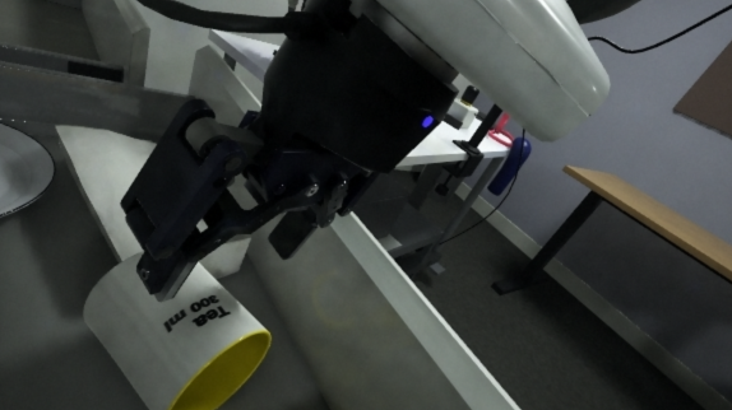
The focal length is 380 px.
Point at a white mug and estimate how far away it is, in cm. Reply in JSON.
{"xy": [188, 374], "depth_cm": 21.2}
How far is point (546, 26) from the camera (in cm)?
7.9
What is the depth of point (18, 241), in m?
0.314
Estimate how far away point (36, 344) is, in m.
0.257
